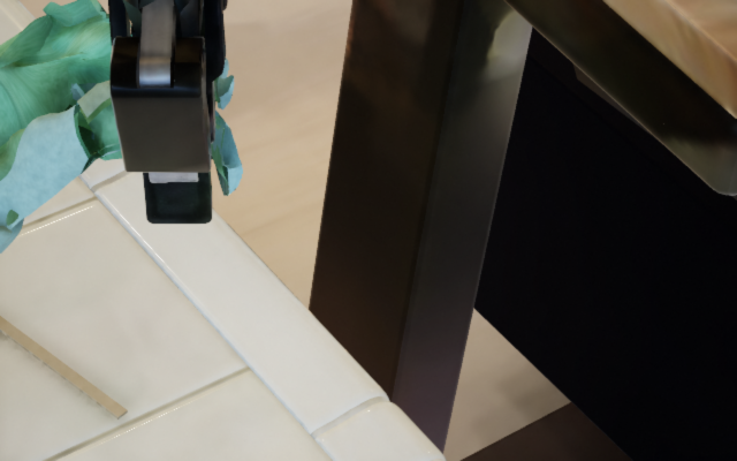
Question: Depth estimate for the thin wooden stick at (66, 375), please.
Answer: 0.92 m

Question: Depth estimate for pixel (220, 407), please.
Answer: 0.92 m

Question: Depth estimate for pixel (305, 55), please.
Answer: 2.52 m

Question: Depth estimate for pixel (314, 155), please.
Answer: 2.41 m

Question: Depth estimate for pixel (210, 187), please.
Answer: 0.80 m

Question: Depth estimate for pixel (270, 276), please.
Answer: 0.97 m

